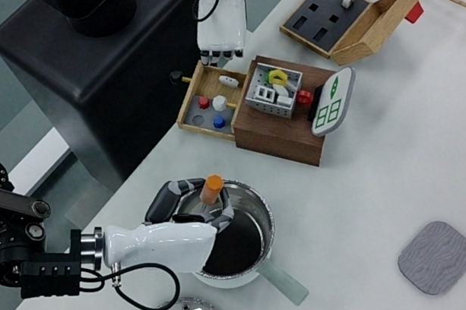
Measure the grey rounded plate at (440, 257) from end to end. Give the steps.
Actual span: about 11.7 cm
Edge pixels: (412, 283), (458, 231)
Apparent span = sqrt((458 - 412)^2 + (283 - 231)^2) = 69 px
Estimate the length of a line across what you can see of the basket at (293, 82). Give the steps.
Actual span: about 10.7 cm
Edge pixels: (250, 84), (312, 99)
Apparent span = sqrt((312 - 250)^2 + (99 - 84)^2) = 64 px
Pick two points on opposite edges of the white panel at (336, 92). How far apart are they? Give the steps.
Actual span: about 11.9 cm
Edge pixels: (324, 134), (345, 66)
Apparent span = sqrt((345 - 324)^2 + (134 - 66)^2) = 71 px
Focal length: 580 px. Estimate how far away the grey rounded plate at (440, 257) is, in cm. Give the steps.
Depth = focal length * actual span / apparent span = 580 * 11.7 / 69 = 98.3 cm
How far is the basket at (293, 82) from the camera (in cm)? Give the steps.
Depth = focal length * actual span / apparent span = 580 * 10.7 / 64 = 97.0 cm
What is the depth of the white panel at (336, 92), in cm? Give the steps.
Depth = focal length * actual span / apparent span = 580 * 11.9 / 71 = 97.2 cm
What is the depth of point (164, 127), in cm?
147.0
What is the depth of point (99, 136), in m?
1.254
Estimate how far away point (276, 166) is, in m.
1.024
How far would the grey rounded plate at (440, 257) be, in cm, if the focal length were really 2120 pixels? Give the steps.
Depth = focal length * actual span / apparent span = 2120 * 11.7 / 69 = 359.5 cm
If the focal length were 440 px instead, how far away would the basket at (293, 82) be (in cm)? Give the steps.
Depth = focal length * actual span / apparent span = 440 * 10.7 / 64 = 73.6 cm
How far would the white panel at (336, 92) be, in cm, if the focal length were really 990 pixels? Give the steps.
Depth = focal length * actual span / apparent span = 990 * 11.9 / 71 = 165.9 cm
